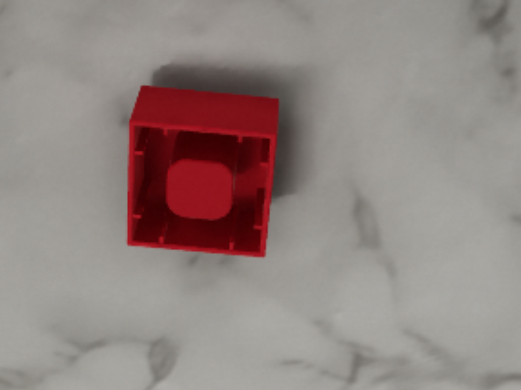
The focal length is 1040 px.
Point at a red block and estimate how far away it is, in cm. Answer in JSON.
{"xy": [195, 194], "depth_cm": 23.0}
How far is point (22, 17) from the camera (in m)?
0.234
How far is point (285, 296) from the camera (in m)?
0.273
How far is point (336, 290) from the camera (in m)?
0.272
